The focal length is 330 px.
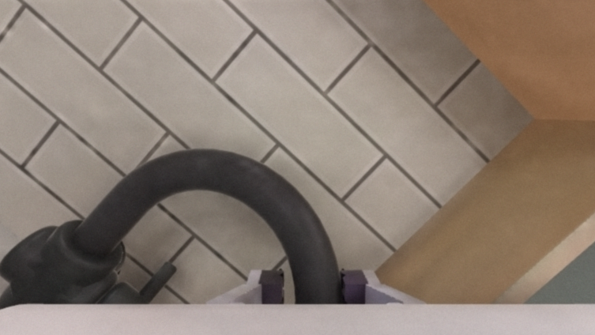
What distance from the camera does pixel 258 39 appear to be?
18.3cm

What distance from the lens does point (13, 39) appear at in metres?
0.18

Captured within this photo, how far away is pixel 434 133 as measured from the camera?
7.50 inches

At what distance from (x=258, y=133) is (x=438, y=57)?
10.8 cm

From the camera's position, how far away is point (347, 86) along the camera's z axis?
18.7 cm

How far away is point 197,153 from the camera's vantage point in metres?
0.15

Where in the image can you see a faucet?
(248, 188)

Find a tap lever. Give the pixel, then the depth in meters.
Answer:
[121,290], 0.171 meters

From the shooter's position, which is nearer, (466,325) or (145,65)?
(466,325)

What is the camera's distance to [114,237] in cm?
16.1

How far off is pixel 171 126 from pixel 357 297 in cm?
13.5

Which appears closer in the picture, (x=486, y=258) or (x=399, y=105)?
(x=486, y=258)

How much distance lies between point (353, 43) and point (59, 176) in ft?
0.61

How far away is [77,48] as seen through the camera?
18.4 cm

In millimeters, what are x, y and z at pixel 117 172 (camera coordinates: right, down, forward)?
(-105, 3, 195)

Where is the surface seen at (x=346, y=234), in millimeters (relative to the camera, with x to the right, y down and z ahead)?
(30, 40, 201)

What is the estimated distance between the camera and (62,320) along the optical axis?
0.09m

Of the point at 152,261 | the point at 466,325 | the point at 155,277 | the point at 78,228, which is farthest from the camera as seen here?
the point at 152,261

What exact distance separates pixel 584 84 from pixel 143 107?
212mm
